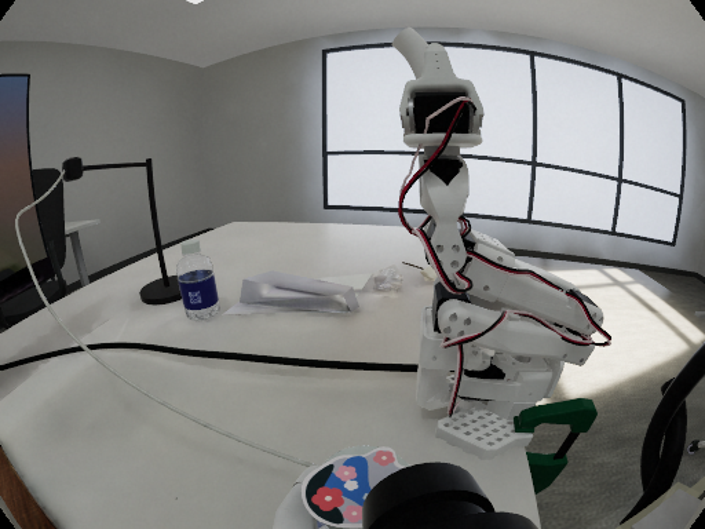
How far off is the white robot arm component seen at (438, 57) from whoever took this picture, in inches?
Roughly 5.5 inches.
Need to know how much deeper the spot at pixel (332, 309) is than the spot at pixel (417, 92). (Unit: inches)
Roughly 11.4 inches.
is the spot at pixel (390, 285) nearer to camera compared to the spot at pixel (442, 328)
True or false?
False.
From where the camera stands, is the spot at pixel (291, 507) or the spot at pixel (470, 240) closer?
The spot at pixel (291, 507).
Need depth of the spot at pixel (346, 496) from the camera. (Unit: inches)
Roughly 2.5 inches.
